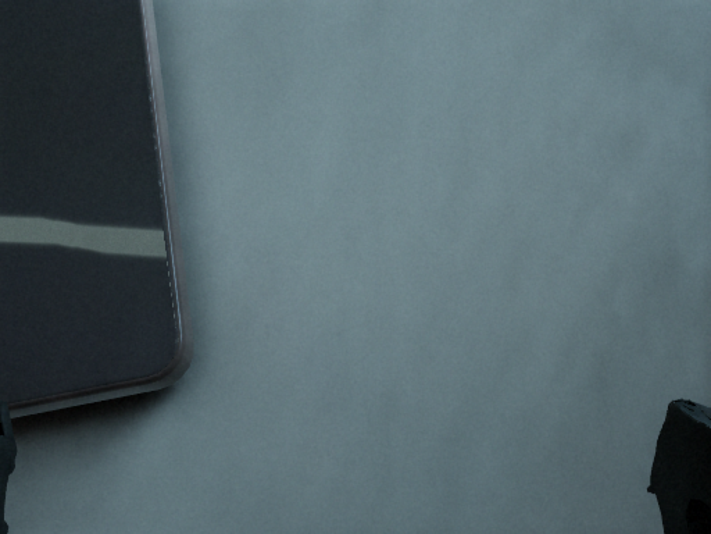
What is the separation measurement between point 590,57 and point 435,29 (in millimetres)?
43

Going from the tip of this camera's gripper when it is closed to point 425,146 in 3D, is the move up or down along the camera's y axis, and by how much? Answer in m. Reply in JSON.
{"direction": "up", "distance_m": 0.055}

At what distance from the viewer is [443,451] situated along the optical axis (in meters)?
0.153

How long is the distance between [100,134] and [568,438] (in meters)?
0.131

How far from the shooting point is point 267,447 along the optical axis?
15.3 centimetres

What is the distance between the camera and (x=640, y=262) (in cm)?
16.6

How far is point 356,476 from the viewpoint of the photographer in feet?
0.496

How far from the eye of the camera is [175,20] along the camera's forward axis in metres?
0.190

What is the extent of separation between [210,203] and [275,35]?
5.2cm

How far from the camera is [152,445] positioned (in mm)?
154

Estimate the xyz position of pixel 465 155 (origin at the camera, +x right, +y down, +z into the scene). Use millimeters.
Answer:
(28, -29, 176)

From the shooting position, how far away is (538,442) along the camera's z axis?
15.3 centimetres

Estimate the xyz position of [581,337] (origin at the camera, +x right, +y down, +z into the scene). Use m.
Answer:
(0.053, 0.017, 0.161)

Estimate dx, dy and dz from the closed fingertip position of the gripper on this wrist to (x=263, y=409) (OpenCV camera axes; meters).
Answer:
(-0.018, 0.008, 0.061)

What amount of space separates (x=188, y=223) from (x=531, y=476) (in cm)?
10.1

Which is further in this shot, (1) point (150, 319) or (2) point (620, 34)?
(2) point (620, 34)

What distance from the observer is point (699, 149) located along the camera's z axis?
17.6cm

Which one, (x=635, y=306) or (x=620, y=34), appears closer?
(x=635, y=306)

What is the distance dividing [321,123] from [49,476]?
0.350 feet

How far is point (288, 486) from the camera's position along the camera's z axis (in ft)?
0.494

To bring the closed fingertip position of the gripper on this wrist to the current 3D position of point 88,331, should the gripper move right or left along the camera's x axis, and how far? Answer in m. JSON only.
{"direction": "left", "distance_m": 0.055}

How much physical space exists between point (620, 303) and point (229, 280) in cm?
9.4

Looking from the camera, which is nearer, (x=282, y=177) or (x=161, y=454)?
(x=161, y=454)

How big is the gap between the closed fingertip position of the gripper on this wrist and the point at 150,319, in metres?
0.070

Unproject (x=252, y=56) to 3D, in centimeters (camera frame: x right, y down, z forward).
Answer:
(-2.8, -5.7, 18.6)
